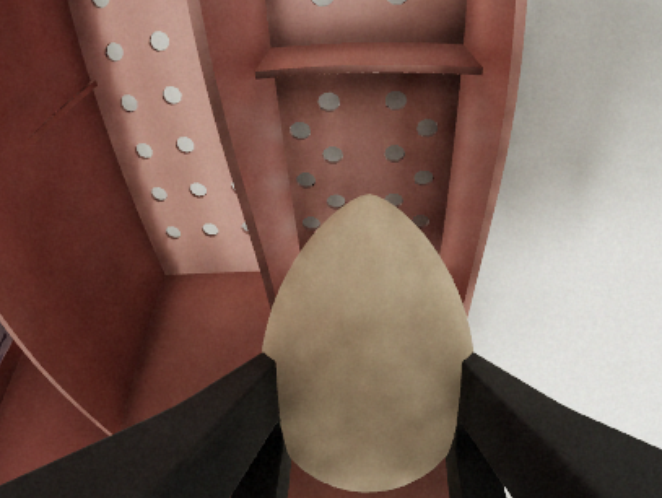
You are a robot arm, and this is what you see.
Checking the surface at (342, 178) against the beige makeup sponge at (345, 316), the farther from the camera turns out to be the surface at (342, 178).
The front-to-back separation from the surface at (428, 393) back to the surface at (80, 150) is five centimetres.
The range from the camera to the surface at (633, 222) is thirteen centimetres.
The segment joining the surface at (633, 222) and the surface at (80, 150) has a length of eighteen centimetres.
